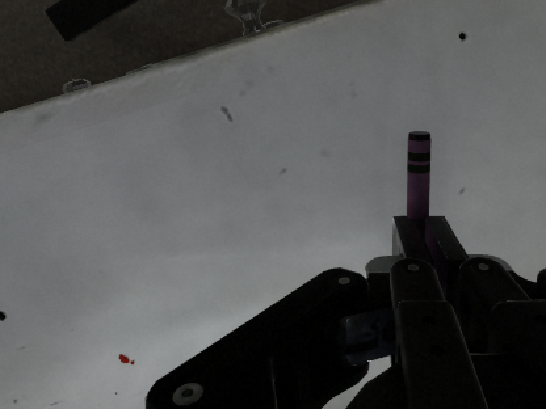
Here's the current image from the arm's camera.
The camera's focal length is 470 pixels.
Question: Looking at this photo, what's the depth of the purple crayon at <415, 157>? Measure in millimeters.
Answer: 151

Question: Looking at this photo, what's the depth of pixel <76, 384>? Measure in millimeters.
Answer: 283

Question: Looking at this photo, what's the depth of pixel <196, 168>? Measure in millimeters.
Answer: 231

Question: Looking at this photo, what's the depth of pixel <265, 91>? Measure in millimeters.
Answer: 214

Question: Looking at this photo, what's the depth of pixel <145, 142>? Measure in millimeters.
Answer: 229

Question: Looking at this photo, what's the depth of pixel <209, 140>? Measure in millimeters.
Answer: 225

